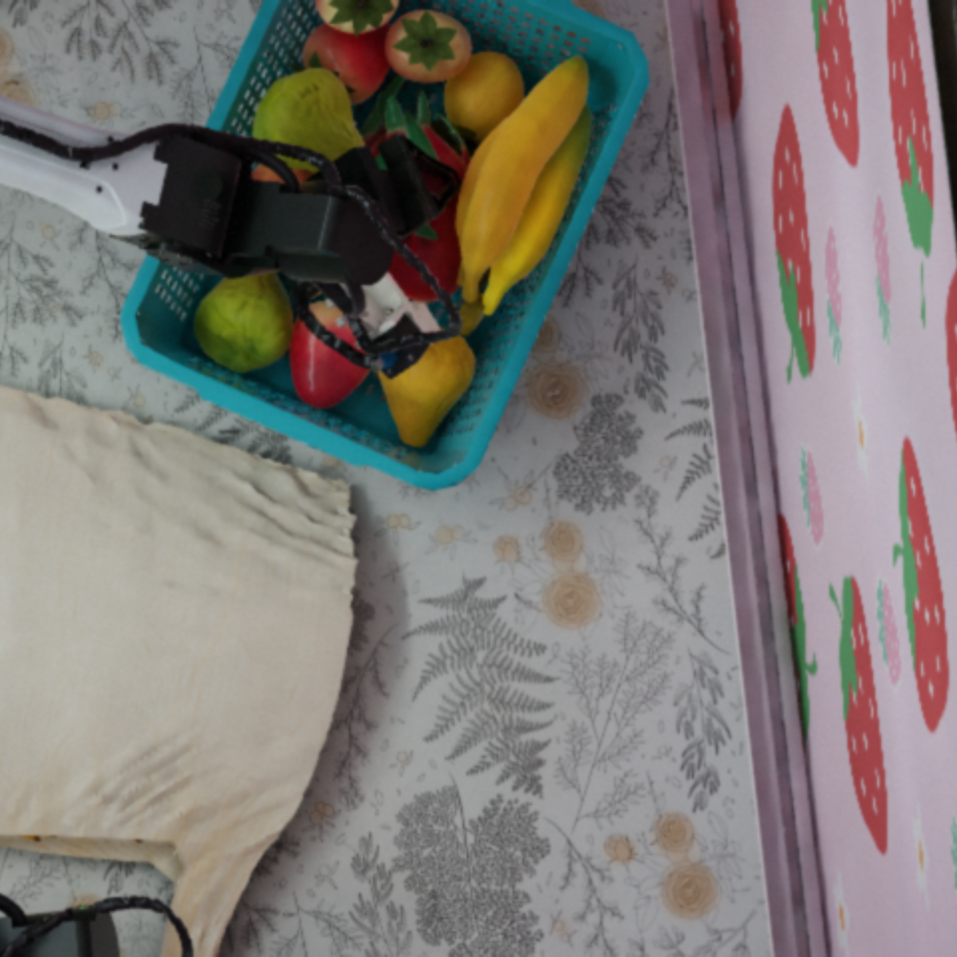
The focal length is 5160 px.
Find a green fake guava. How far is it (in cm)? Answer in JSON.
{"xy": [236, 333], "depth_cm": 353.4}
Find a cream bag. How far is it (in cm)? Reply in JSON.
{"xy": [178, 585], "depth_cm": 351.3}
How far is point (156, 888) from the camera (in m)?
3.529
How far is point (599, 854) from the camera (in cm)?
353.5
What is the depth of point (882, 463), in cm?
308.1
